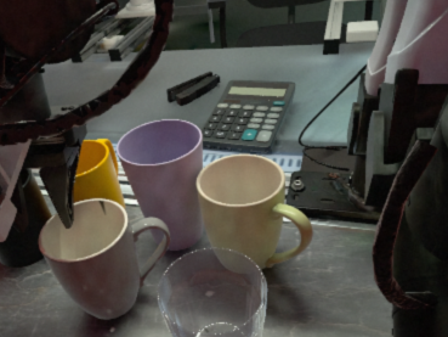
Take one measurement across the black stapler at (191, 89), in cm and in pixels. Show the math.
True size ≈ 11.4 cm
Edge pixels: (167, 100), (219, 78)
Size in the image = sqrt((219 - 167)^2 + (100 - 78)^2) = 56 px
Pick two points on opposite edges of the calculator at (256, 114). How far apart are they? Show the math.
True size ≈ 11.5 cm
Edge pixels: (213, 110), (285, 118)
Size in the image = sqrt((285 - 213)^2 + (118 - 110)^2) = 72 px
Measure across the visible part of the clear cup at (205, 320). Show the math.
True size ≈ 7.3 cm
Edge pixels: (170, 332), (267, 300)
Size in the image = sqrt((267 - 170)^2 + (332 - 300)^2) = 102 px
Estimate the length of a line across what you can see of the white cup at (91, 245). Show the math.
True size ≈ 11.0 cm
Edge pixels: (48, 219), (144, 278)
Size in the image = sqrt((144 - 48)^2 + (278 - 219)^2) = 113 px
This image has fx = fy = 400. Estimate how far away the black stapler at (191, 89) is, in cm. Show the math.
Distance = focal length * true size / size in the image = 400 * 11.4 / 56 = 81.4 cm
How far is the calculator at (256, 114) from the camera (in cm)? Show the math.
Distance = focal length * true size / size in the image = 400 * 11.5 / 72 = 63.9 cm
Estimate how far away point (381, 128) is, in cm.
23.7
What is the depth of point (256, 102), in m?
0.641
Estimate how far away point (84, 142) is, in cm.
48.9
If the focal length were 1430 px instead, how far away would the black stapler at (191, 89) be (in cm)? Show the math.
Distance = focal length * true size / size in the image = 1430 * 11.4 / 56 = 291.1 cm
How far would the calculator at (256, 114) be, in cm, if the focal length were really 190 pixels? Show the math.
Distance = focal length * true size / size in the image = 190 * 11.5 / 72 = 30.3 cm
